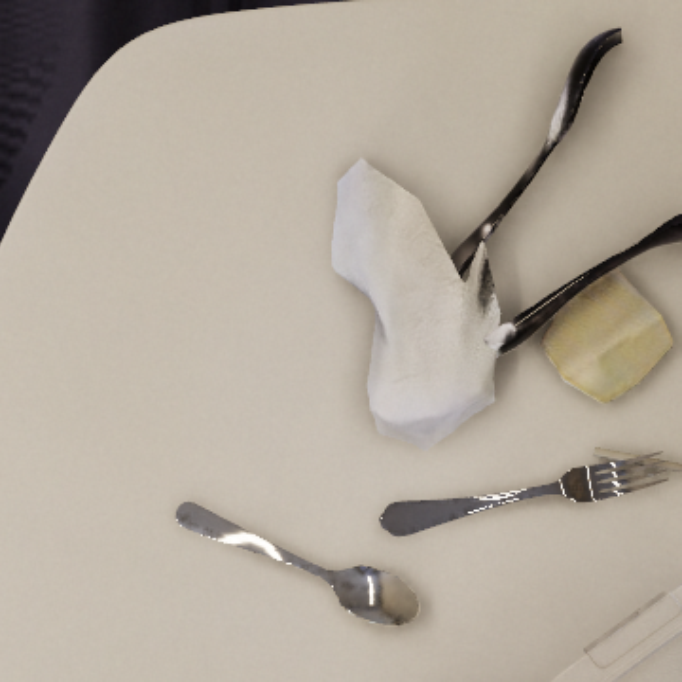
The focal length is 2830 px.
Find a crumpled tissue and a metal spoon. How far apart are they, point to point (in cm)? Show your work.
Crumpled tissue: pixel (446, 387), depth: about 178.0 cm
Metal spoon: pixel (383, 599), depth: about 179.0 cm
Difference in the image plane: about 14.0 cm
Depth difference = 179.0 - 178.0 = 1.0 cm
Straight-line distance = sqrt(difference in the image plane^2 + depth difference^2) = sqrt(14.0^2 + 1.0^2) = 14.0 cm
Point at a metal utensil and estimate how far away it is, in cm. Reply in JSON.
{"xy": [588, 491], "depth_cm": 178.4}
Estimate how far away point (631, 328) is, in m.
1.793
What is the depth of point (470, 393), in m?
1.781
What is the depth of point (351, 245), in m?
1.830
